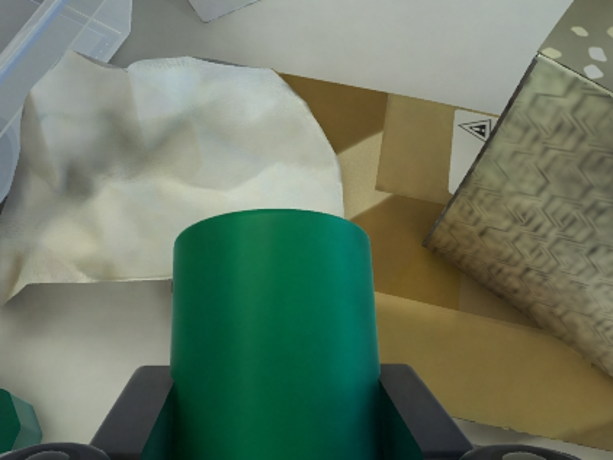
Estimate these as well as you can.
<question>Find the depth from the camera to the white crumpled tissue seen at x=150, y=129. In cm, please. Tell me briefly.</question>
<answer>Approximately 30.9 centimetres.</answer>
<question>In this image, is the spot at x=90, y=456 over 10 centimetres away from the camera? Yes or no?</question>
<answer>No.</answer>
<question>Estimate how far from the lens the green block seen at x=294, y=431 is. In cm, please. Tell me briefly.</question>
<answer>8.3 centimetres, roughly.</answer>
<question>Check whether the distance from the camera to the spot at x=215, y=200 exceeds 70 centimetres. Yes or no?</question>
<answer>No.</answer>
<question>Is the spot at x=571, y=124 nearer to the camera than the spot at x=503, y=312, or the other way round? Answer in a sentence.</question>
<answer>The spot at x=571, y=124 is the nearer one.</answer>
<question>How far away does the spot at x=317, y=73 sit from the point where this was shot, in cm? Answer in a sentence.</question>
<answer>That's 40.5 centimetres.</answer>
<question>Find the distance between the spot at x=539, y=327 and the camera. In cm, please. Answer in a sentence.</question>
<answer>It's 30.2 centimetres away.</answer>
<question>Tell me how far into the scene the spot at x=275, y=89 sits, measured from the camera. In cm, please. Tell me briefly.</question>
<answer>Approximately 33.8 centimetres.</answer>
